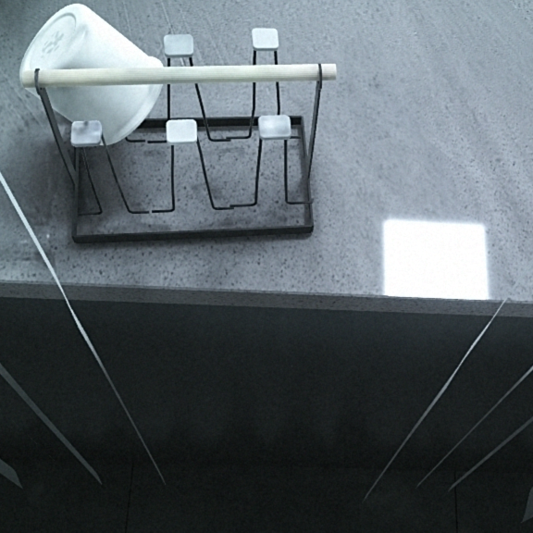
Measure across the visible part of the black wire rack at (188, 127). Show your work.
Actual size ≈ 19.0 cm
Opposite edges: (177, 35), (187, 238)
Size in pixels = √((187 − 177)² + (238 − 35)²) = 203 px
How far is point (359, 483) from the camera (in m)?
1.594
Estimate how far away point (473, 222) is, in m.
0.861
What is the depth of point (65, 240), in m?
0.807
